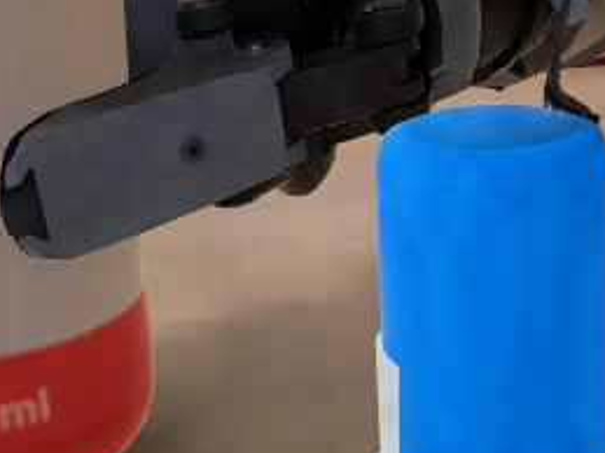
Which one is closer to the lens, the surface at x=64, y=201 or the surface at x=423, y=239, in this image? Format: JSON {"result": "surface at x=423, y=239"}
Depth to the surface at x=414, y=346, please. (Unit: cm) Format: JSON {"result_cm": 14.8}
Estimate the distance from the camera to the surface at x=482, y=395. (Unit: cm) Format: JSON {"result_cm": 14.5}
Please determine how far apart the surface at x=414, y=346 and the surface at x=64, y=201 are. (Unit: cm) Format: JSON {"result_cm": 8.5}
